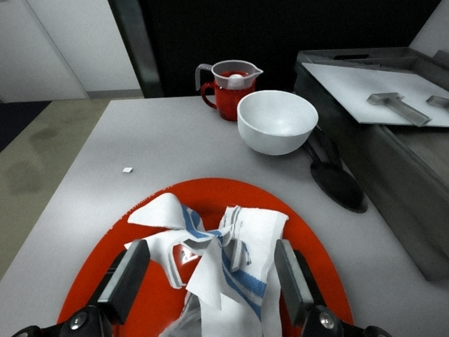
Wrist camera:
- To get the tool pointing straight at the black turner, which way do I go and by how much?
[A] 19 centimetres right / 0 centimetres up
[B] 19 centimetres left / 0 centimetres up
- A
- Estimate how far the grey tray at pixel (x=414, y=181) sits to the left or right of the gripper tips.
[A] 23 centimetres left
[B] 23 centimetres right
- B
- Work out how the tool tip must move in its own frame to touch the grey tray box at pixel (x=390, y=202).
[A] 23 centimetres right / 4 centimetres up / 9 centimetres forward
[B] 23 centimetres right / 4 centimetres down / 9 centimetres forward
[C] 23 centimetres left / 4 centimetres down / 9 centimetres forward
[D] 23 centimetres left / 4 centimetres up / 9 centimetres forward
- B
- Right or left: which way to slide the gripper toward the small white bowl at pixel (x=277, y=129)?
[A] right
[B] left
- A
